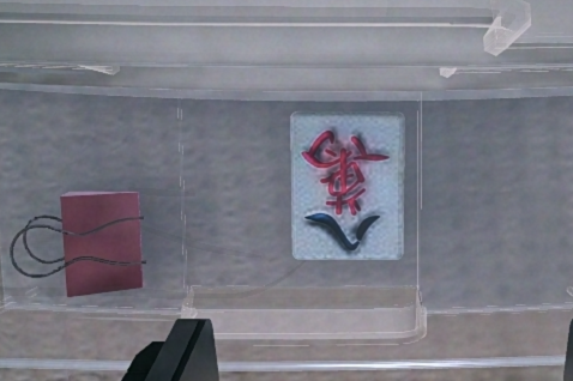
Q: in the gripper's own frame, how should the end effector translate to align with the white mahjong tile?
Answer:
Left 0.9 cm; up 2.1 cm
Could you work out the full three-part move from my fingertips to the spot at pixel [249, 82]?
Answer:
Left 3.2 cm; up 5.7 cm; forward 1.9 cm
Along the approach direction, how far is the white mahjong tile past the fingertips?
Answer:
4.5 cm
